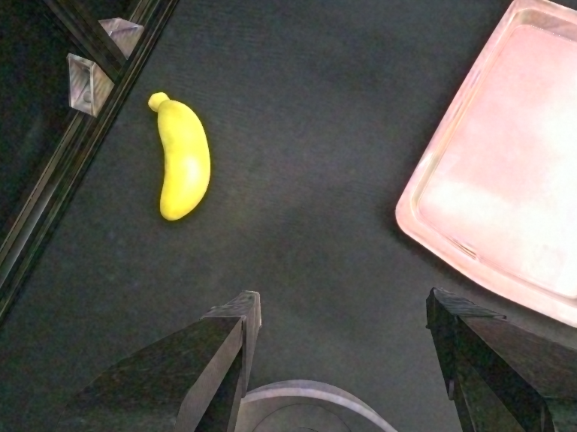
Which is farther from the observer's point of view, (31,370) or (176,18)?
(176,18)

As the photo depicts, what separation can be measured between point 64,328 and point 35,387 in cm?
3.9

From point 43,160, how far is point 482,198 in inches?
11.99

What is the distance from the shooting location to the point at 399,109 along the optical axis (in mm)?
321

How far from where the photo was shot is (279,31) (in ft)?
1.12

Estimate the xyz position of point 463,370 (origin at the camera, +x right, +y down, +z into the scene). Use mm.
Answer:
(49, 44, 119)

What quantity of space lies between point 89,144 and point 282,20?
173mm

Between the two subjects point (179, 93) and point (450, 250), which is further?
point (179, 93)

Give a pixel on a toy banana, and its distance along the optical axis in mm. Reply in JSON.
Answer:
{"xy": [179, 137], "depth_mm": 293}

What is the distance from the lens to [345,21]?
0.34 metres

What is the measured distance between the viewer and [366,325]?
0.29 m

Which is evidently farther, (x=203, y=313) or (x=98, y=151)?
(x=98, y=151)

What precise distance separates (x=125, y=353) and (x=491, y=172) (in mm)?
280

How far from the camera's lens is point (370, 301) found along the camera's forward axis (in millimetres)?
290

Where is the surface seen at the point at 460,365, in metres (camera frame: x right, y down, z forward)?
(0.049, 0.043, 0.120)

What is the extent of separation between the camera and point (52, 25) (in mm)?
270

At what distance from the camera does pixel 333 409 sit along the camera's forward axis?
265 mm

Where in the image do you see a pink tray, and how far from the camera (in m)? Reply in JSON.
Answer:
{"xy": [534, 106], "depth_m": 0.311}

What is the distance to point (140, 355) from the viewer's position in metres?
0.10
